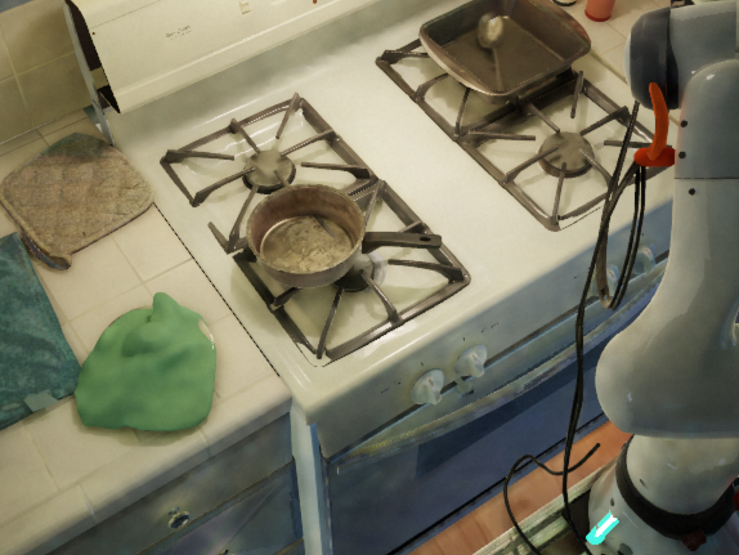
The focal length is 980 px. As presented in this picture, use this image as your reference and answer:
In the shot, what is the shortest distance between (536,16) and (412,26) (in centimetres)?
21.2

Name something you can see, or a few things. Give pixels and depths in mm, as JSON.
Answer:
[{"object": "counter drawer", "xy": [124, 529], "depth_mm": 1271}, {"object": "green cloth", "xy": [177, 368], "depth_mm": 1258}, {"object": "dark baking pan", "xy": [477, 45], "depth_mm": 1645}, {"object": "saucepan", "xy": [316, 256], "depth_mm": 1379}, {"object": "quilted pot holder", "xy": [59, 211], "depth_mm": 1430}, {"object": "stove knob", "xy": [471, 361], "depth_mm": 1364}]

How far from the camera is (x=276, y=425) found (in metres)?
1.319

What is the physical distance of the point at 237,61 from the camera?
1479 mm

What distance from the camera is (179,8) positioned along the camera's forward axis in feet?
4.568

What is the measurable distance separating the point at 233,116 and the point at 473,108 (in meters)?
0.390

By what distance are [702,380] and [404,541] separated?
1016 millimetres

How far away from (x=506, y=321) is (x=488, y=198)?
194 millimetres

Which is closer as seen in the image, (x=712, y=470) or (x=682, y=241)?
(x=682, y=241)

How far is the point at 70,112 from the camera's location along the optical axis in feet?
5.095

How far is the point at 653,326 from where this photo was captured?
3.015 ft

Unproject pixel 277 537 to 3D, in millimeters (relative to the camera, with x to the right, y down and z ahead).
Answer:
(-151, 425, 1610)

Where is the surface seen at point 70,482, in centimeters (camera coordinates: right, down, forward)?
(-36.5, 24.9, 119.7)

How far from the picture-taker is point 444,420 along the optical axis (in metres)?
1.419

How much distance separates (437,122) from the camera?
156.7 cm

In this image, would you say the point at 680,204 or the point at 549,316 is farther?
the point at 549,316

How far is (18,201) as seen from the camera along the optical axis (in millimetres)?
1438

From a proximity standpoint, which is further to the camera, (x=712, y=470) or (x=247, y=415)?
(x=247, y=415)
